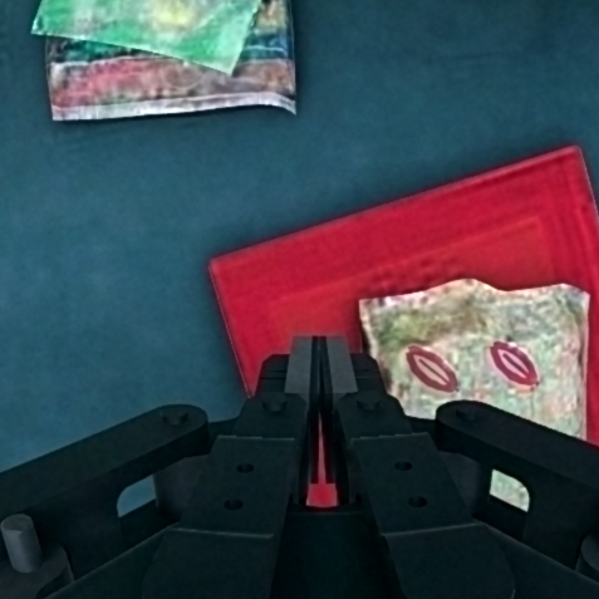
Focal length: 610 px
[request] Camera-to-point (x=401, y=283) range? (Unit: cm) Tell me briefly.
[reply] It's roughly 23.2 cm from the lens.
[request] What's the additional depth of point (x=512, y=335) compared with point (x=121, y=457)? (Unit: cm) Tell me briefly.
[reply] Looks like 11.9 cm.
[request] Tell me how far it is between point (x=121, y=457) and point (x=512, y=335). (Unit: cm) Tell me briefly.
[reply] 16.1 cm or so.
[request] Depth estimate for point (x=553, y=318), please. (Unit: cm) Tell me briefly.
[reply] Depth: 21.6 cm.
[request] Please determine how far apart point (x=91, y=566) and point (x=148, y=291) are. (Unit: cm) Tell me briefly.
[reply] Approximately 16.3 cm.
[request] what is distance of point (x=91, y=566) to the camera
(Unit: cm) Tell me briefly.
[reply] Point (x=91, y=566) sits about 9.1 cm away.
[request] If I drew a straight line from point (x=241, y=290) to point (x=401, y=283), how long would it be? (Unit: cm) Tell me briefly.
[reply] Roughly 6.1 cm.
